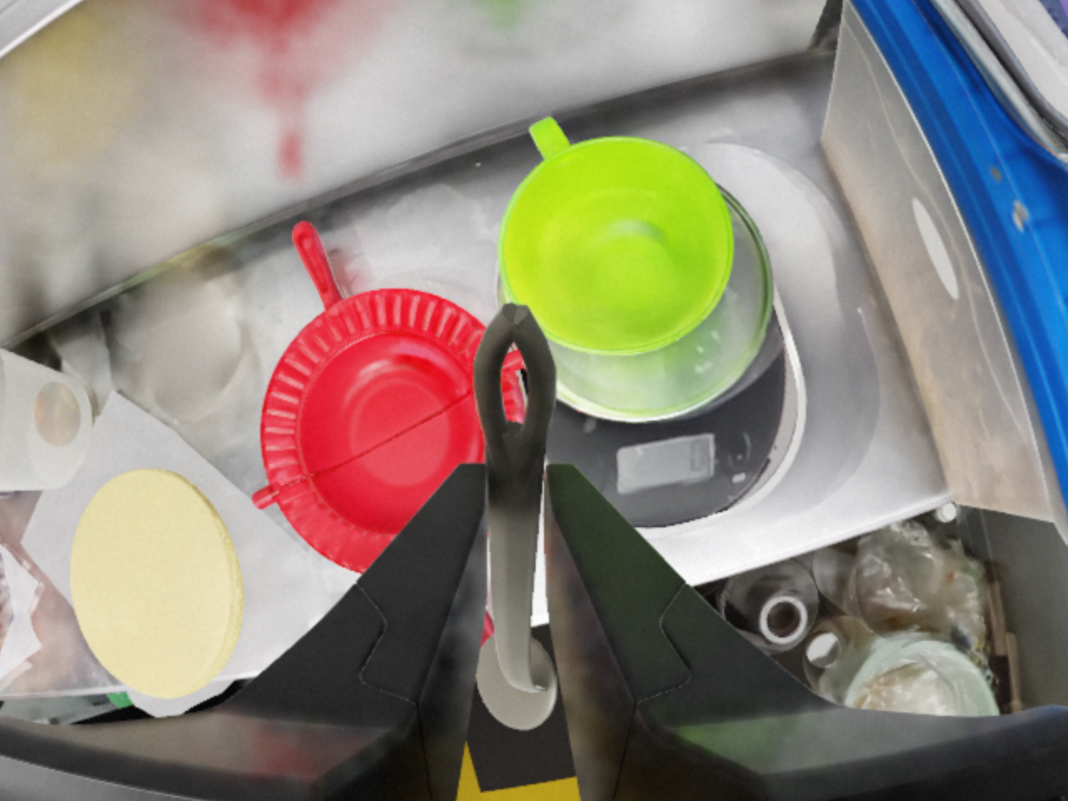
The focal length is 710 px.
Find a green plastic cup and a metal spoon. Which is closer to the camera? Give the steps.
Green plastic cup: at (579, 232), depth ≈ 37.6 cm
Metal spoon: at (513, 509), depth ≈ 10.6 cm
Comparison: 10.6 < 37.6
Answer: metal spoon
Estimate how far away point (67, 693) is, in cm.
45.6
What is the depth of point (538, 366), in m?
0.081
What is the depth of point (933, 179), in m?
0.254
